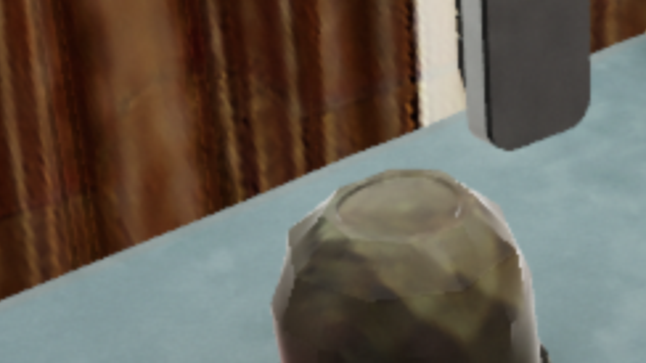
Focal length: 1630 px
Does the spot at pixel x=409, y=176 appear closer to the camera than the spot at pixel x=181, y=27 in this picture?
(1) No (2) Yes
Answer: 2
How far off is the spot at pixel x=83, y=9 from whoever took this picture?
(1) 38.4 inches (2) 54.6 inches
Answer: 1
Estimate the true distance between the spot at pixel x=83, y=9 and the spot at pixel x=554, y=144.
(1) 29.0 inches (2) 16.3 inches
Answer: 2
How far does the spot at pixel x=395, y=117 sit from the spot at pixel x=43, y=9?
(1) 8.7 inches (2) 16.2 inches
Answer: 1
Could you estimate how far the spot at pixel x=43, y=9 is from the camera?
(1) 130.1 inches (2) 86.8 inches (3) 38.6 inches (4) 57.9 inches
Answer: 3
